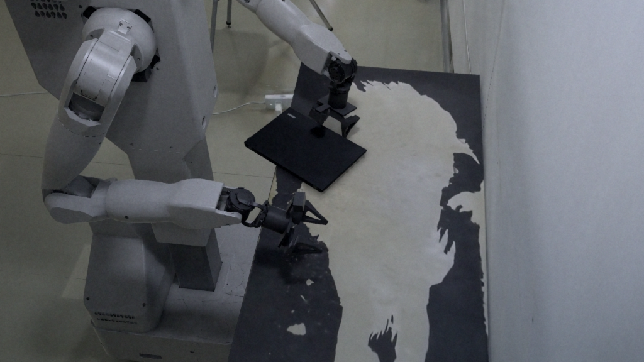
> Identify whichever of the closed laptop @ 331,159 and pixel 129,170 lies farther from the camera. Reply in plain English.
Pixel 129,170 is farther.
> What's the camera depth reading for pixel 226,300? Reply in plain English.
2.26m.
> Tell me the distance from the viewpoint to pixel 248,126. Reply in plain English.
Estimated at 3.20m.
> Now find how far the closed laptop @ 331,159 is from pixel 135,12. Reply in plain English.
About 0.76m, straight-line.
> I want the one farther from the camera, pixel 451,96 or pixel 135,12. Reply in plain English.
My answer is pixel 451,96.
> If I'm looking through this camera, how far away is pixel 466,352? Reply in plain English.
Approximately 1.60m.
